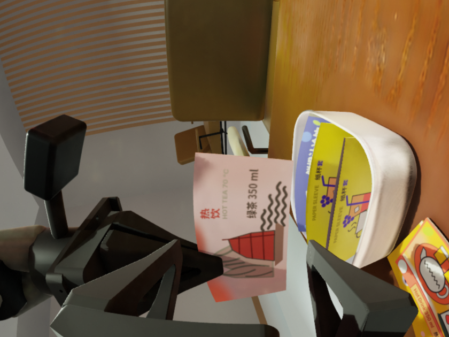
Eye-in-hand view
width of the pale pink illustrated card @ [239, 213]: 0.06 meters
distance camera to the pale pink illustrated card @ [239, 213]: 0.17 meters
